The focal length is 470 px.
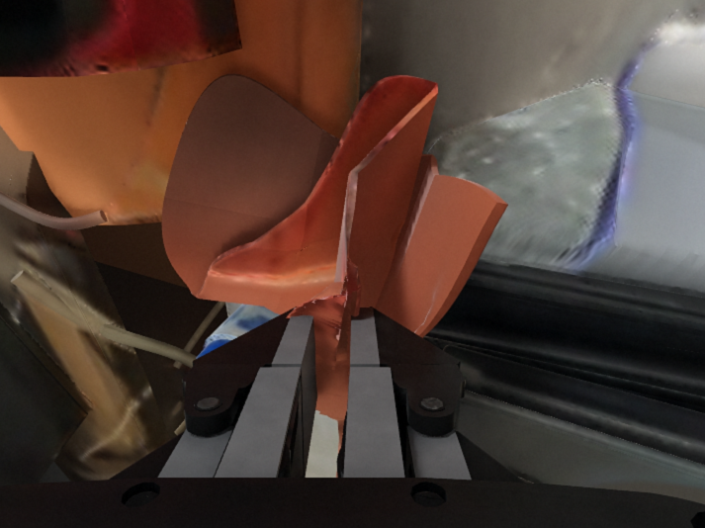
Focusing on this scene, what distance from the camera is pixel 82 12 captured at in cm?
11.7

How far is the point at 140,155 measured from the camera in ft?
0.67

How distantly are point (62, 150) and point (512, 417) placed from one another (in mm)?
228

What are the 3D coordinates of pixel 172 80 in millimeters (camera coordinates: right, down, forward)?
(-67, -69, 174)

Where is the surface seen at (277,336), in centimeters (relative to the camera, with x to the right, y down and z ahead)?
(-1.8, 1.7, 11.0)

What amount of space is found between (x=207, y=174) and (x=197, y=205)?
13mm

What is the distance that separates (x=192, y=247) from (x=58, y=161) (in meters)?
0.10

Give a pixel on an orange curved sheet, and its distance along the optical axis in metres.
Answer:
[359,215], 0.156 metres

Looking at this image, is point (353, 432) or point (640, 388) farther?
point (640, 388)

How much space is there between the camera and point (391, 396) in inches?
3.21

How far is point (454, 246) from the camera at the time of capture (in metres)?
0.11

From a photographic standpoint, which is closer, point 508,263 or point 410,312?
point 410,312

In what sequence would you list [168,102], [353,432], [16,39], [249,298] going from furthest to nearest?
[249,298], [168,102], [16,39], [353,432]

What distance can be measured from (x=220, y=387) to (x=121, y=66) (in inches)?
3.74

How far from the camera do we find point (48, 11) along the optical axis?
117mm

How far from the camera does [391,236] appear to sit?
19.7 cm

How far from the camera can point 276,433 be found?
0.232ft

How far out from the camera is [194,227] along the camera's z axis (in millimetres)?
184
